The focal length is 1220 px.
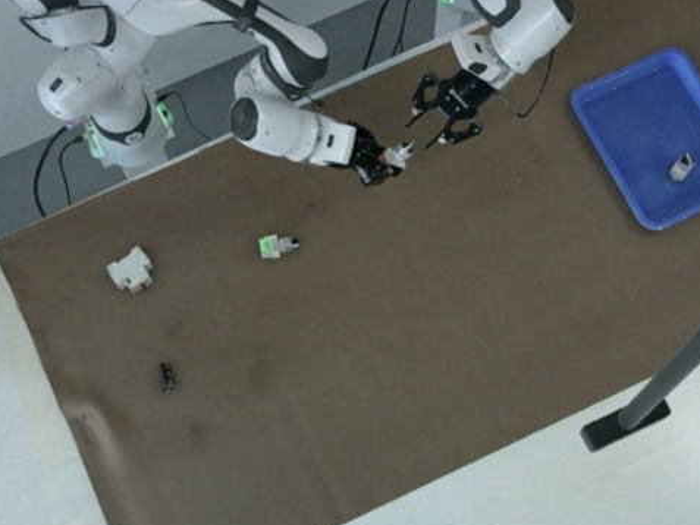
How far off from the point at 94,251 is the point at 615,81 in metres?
1.093

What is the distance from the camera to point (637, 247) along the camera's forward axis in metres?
2.381

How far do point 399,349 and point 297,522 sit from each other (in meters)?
0.379

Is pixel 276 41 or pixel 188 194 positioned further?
pixel 188 194

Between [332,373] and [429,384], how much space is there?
0.185 metres

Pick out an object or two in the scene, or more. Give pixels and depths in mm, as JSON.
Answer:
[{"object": "blue tray", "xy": [677, 122], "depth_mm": 2463}, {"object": "white circuit breaker", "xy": [125, 272], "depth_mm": 2365}]

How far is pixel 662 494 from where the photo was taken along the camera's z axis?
7.331 ft

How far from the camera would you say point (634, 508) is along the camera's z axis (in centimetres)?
222.9

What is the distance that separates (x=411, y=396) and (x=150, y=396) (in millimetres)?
496

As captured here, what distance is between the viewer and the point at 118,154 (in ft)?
8.344

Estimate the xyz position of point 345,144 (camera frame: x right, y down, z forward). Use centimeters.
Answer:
(-0.7, -19.4, 201.8)

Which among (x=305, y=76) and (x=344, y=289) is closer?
(x=305, y=76)

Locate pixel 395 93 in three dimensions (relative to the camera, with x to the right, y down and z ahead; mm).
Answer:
(93, -346, 2509)

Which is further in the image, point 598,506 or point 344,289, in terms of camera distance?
point 344,289

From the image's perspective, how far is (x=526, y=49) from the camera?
6.537 feet

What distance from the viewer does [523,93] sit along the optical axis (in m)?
2.487

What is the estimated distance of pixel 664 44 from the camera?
8.270 feet

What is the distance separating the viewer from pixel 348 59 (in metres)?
3.374
